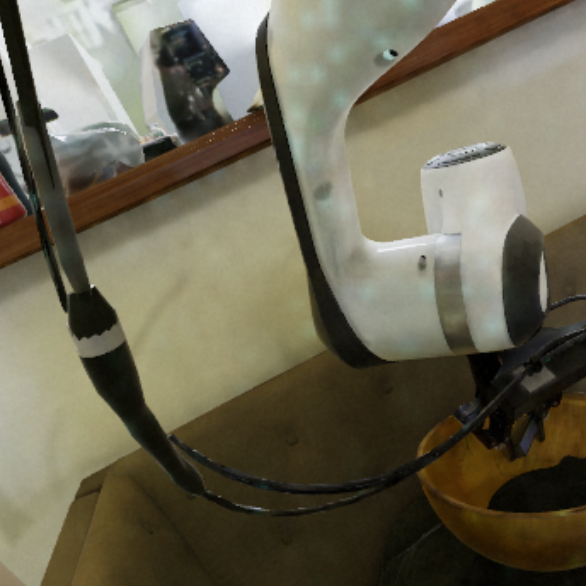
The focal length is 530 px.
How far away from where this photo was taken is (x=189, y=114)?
70.01 inches

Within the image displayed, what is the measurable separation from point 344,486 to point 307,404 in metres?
0.371

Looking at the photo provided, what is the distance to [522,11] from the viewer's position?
77.5cm

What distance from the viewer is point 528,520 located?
452mm

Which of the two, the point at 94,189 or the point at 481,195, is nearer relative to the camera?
the point at 481,195

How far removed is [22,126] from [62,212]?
0.95 inches

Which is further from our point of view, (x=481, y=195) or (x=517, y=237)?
(x=481, y=195)

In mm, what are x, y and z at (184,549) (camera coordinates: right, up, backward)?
(-147, -359, -722)

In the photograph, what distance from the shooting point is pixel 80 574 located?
0.571 m

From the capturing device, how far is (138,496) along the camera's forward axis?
0.723 meters

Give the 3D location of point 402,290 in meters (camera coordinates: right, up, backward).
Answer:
(0.080, 0.000, -0.374)

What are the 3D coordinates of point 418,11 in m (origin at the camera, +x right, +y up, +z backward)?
(0.064, 0.135, -0.275)

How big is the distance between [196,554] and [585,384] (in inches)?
25.13

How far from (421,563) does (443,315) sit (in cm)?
41.8

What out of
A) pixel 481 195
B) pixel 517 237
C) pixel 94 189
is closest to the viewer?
pixel 517 237

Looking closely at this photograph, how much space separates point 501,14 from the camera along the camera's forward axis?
77.1cm

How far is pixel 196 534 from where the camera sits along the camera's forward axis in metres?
0.744

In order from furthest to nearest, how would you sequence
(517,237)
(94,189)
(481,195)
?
1. (94,189)
2. (481,195)
3. (517,237)

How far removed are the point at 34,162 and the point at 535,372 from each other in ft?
1.269

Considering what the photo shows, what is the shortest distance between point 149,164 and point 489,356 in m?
0.505

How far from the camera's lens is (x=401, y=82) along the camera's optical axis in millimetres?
836

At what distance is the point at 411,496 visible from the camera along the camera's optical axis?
743 millimetres
